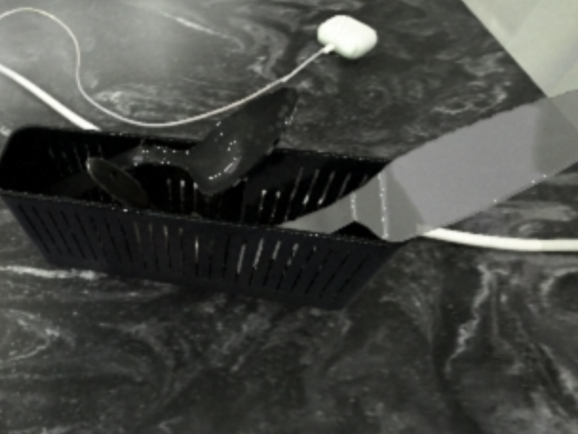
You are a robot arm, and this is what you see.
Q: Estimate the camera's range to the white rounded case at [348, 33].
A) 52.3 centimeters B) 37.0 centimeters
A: A) 52.3 centimeters
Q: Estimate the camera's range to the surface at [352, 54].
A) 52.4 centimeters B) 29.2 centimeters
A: A) 52.4 centimeters
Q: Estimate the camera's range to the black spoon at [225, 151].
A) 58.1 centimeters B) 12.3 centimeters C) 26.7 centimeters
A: C) 26.7 centimeters
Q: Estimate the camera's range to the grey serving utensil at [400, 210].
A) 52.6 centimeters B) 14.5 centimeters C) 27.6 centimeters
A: C) 27.6 centimeters
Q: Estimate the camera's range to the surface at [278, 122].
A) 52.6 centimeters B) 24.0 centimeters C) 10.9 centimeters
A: B) 24.0 centimeters
